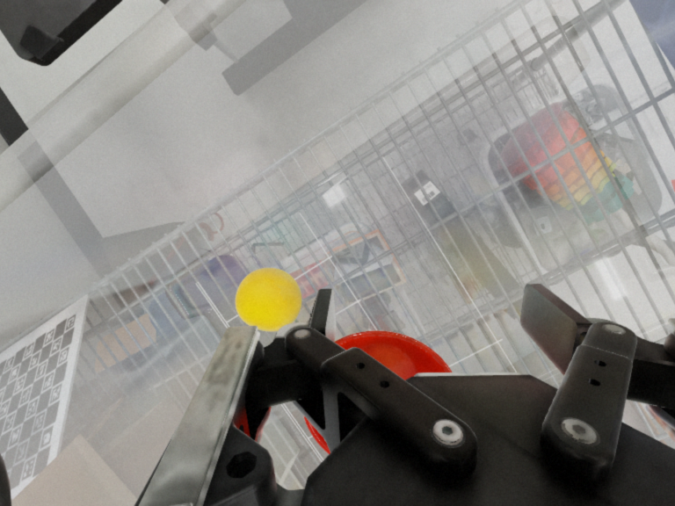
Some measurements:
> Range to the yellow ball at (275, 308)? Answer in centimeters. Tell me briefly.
In camera coordinates, the yellow ball at (275, 308) has a depth of 33.0 cm.
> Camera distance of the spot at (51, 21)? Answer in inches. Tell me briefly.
The range from the camera to the spot at (51, 21) is 13.4 in.
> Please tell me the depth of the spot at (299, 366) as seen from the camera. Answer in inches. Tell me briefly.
In camera coordinates, the spot at (299, 366) has a depth of 4.3 in.
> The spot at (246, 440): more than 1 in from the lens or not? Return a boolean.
true
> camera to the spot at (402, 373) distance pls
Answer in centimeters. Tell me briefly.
The z-distance from the camera to the spot at (402, 373) is 38.1 cm.
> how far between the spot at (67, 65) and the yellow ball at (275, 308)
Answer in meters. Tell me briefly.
The distance of the spot at (67, 65) from the yellow ball at (275, 308) is about 1.326 m.
